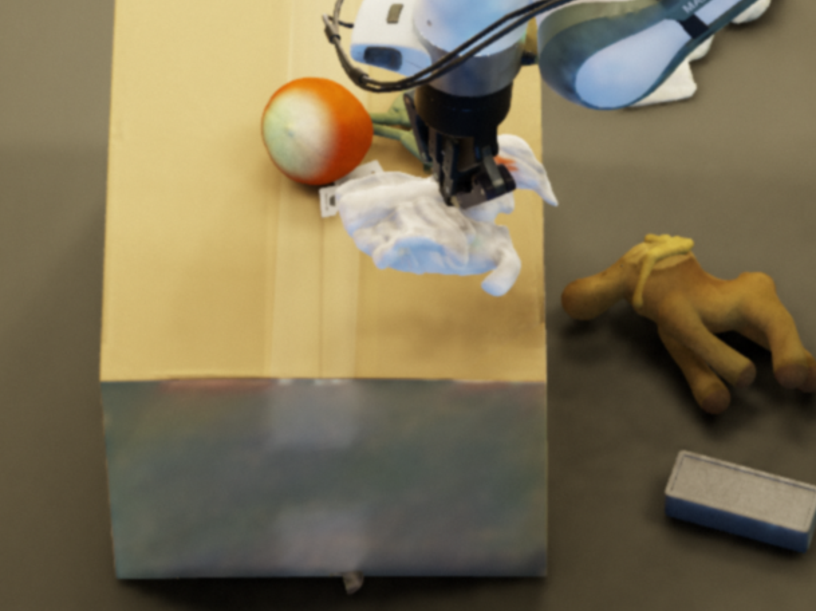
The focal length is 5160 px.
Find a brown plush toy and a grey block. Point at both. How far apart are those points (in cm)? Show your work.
Brown plush toy: pixel (694, 310), depth ≈ 439.8 cm
Grey block: pixel (698, 485), depth ≈ 431.1 cm
Difference across the image ≈ 14.8 cm
Depth difference = 439.8 - 431.1 = 8.7 cm
Straight-line distance = √(difference across the image² + depth difference²) = √(14.8² + 8.7²) = 17.2 cm
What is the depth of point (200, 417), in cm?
414.0
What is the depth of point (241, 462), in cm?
418.6
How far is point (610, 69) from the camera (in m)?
3.79
